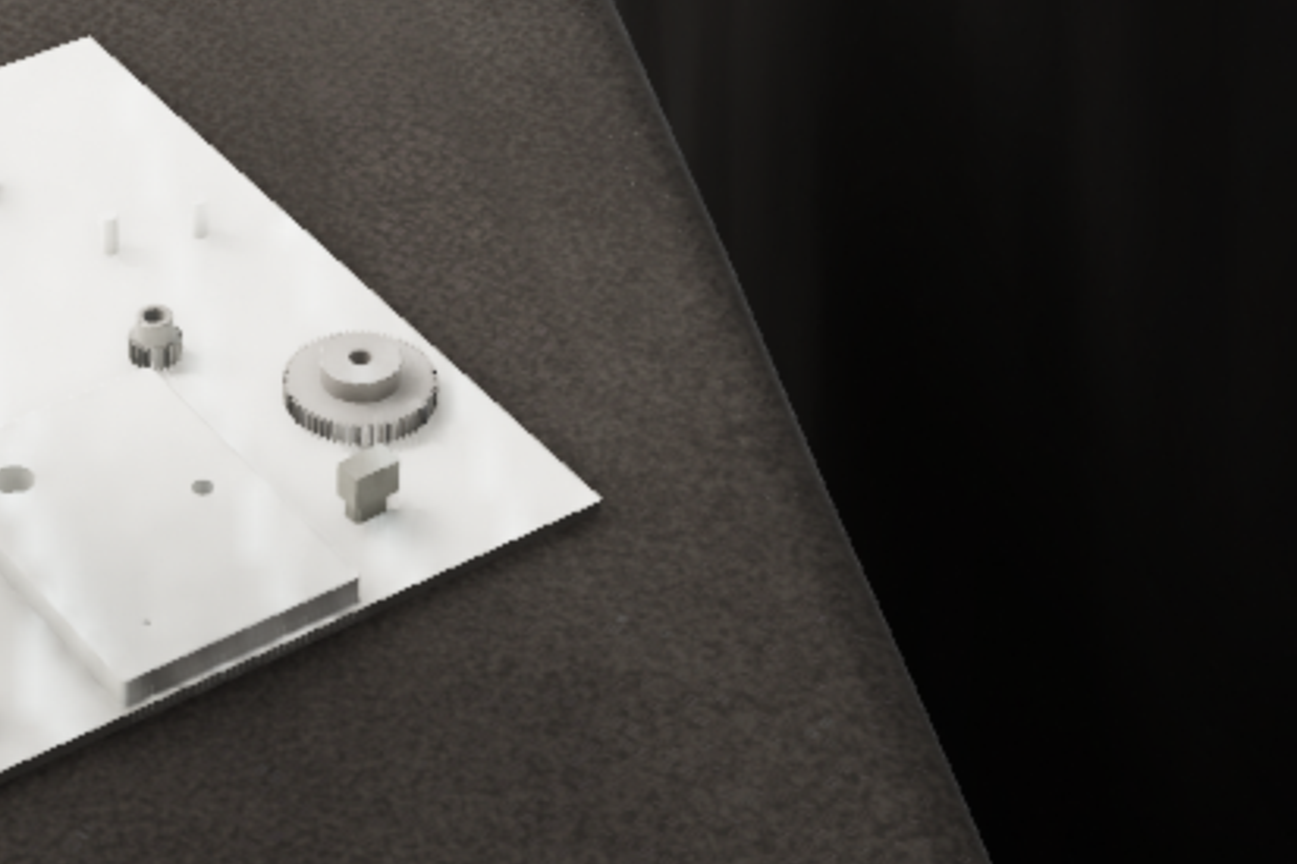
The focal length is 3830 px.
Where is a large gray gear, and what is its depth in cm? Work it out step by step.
Position in the image: (356, 394)
Edges: (282, 388), (436, 388)
Size in pixels = 436 - 282 = 154 px
Physical size ≈ 6.1 cm
Depth = focal length · physical size / size in pixels = 3830 · 6.1 / 154 = 151.7 cm
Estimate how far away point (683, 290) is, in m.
1.606
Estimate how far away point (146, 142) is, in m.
1.675
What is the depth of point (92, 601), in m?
1.418
